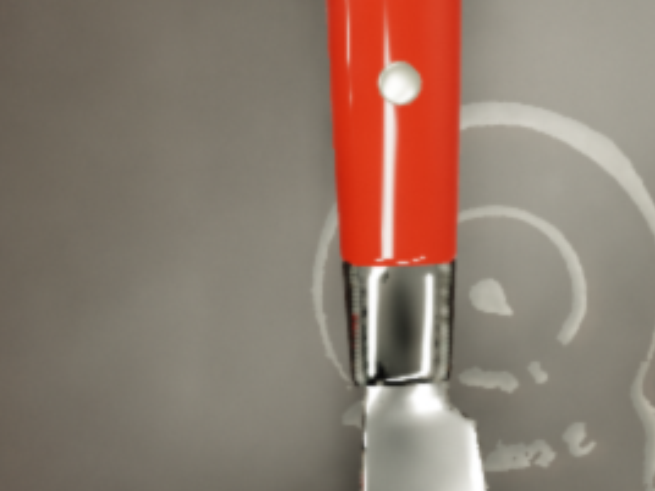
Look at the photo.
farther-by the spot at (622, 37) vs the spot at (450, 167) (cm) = 3.3
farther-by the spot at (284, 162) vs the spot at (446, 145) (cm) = 4.3
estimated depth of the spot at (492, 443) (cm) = 15.9
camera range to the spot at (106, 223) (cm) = 16.1
